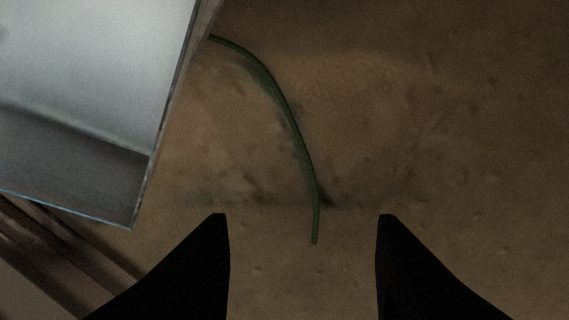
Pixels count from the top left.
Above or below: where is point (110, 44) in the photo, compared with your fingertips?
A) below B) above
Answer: B
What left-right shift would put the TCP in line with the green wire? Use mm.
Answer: left 5 millimetres
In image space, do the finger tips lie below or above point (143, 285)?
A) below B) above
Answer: B
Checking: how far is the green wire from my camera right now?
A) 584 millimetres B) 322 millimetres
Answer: B
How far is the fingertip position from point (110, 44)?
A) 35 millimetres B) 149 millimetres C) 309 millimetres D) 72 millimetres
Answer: B
